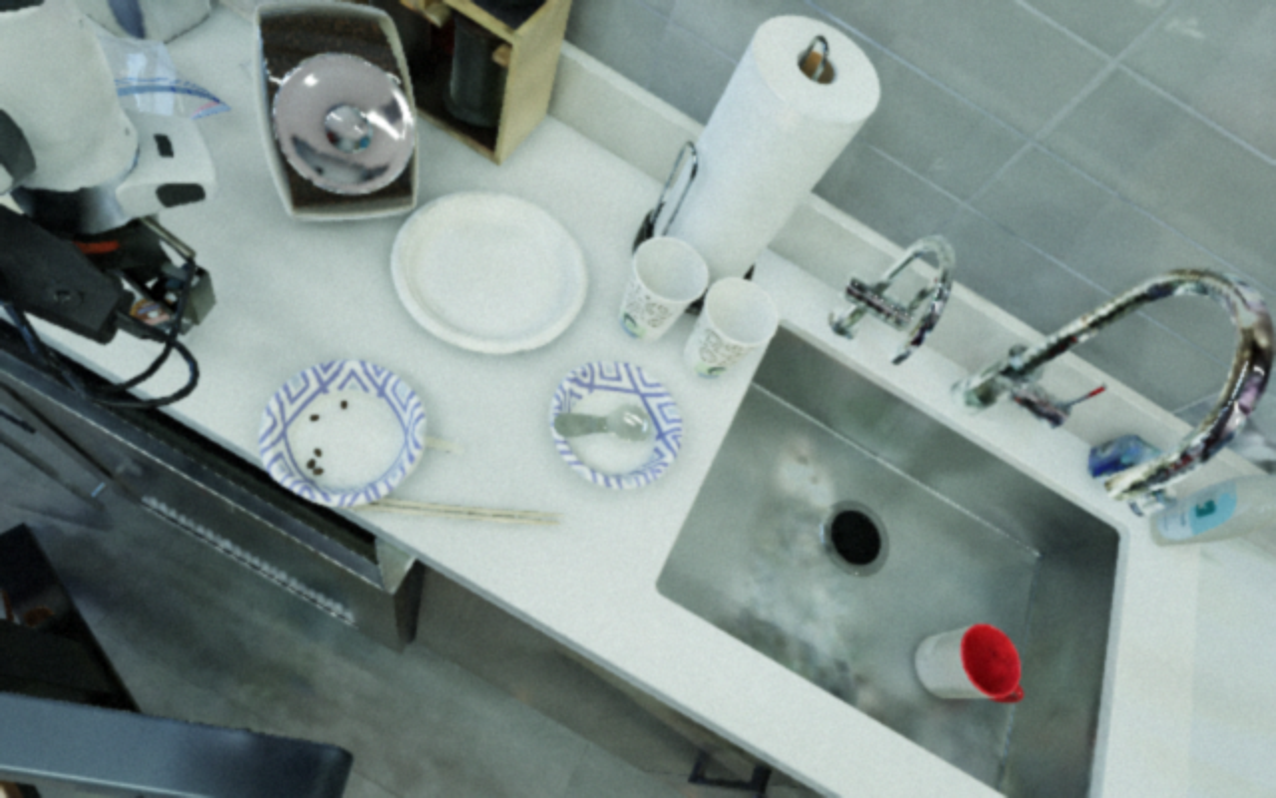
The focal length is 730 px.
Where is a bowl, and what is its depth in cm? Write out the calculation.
Pixel: (365, 451)
Opposite edges: (342, 359), (342, 506)
Size in pixels = 506 - 359 = 147 px
Real size ≈ 15.0 cm
Depth = focal length · real size / size in pixels = 730 · 15.0 / 147 = 74.5 cm
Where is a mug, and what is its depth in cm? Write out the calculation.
Pixel: (967, 653)
Opposite edges: (969, 626), (969, 697)
Size in pixels = 697 - 626 = 71 px
Real size ≈ 8.9 cm
Depth = focal length · real size / size in pixels = 730 · 8.9 / 71 = 91.5 cm
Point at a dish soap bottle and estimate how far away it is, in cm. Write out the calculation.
Pixel: (1209, 507)
Opposite edges: (1208, 486), (1222, 540)
Size in pixels = √((1222 - 1208)² + (540 - 486)²) = 56 px
Real size ≈ 7.0 cm
Depth = focal length · real size / size in pixels = 730 · 7.0 / 56 = 91.2 cm
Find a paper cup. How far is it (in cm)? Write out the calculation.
Pixel: (652, 282)
Opposite edges: (619, 320), (692, 247)
Size in pixels = √((692 - 619)² + (320 - 247)²) = 103 px
Real size ≈ 12.5 cm
Depth = focal length · real size / size in pixels = 730 · 12.5 / 103 = 88.6 cm
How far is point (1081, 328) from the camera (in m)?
0.830
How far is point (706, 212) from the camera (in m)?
0.801
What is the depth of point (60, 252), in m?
0.504
